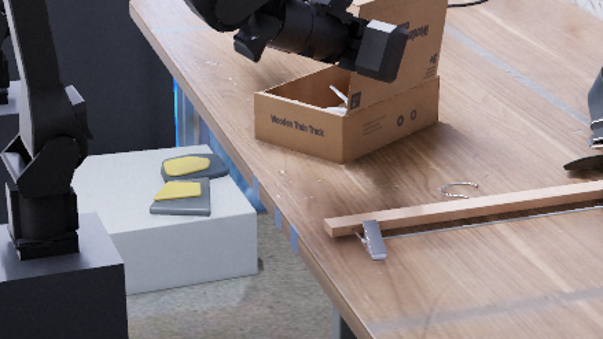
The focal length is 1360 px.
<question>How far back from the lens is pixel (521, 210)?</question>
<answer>151 centimetres.</answer>
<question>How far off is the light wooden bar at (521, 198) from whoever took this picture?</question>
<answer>Estimated at 151 centimetres.</answer>
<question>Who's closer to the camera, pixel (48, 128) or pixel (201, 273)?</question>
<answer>The nearer one is pixel (48, 128).</answer>
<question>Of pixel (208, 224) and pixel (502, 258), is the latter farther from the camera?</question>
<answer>no</answer>
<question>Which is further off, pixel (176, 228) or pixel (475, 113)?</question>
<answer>Pixel (176, 228), it's more distant.</answer>
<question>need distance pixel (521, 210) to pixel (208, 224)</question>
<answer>Roughly 174 centimetres.</answer>
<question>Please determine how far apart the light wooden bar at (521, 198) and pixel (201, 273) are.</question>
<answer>180 centimetres or so.</answer>
